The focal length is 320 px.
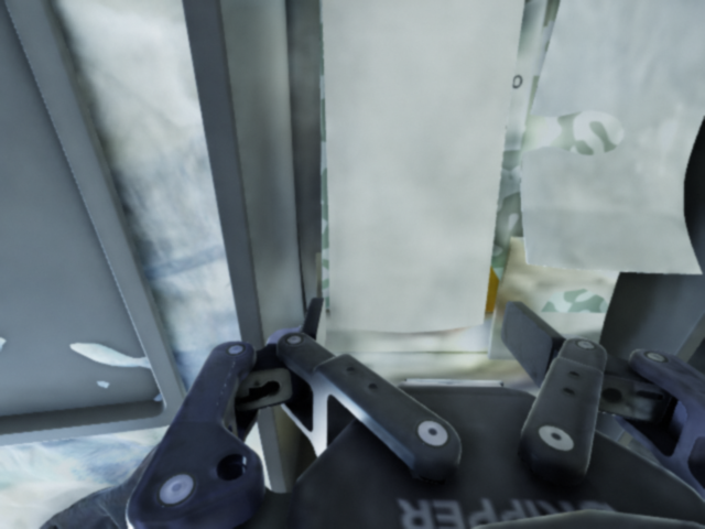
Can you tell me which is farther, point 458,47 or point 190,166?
point 190,166

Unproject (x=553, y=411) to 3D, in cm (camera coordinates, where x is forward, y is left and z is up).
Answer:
(7.3, -4.6, -3.4)

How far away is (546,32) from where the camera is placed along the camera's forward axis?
0.137 m

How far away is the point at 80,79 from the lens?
179 millimetres

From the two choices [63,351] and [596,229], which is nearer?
[596,229]

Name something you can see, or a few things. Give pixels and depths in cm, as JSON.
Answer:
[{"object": "card", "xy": [426, 235], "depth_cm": 16.1}]

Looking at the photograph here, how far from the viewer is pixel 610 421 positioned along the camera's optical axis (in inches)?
9.03

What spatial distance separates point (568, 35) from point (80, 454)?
50.4 cm

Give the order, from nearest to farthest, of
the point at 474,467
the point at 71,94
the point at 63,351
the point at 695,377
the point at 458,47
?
the point at 474,467 → the point at 695,377 → the point at 458,47 → the point at 71,94 → the point at 63,351

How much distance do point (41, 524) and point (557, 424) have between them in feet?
1.879

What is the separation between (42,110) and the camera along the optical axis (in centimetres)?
18.0

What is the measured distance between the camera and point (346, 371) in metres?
0.085

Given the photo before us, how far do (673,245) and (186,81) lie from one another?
0.865 ft

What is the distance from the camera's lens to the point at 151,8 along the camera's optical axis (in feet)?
0.526

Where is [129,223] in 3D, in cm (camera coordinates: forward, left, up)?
(21.8, 15.2, 2.8)

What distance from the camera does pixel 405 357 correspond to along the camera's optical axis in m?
0.204

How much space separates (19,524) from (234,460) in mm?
526

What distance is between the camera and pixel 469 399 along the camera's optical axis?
0.087 meters
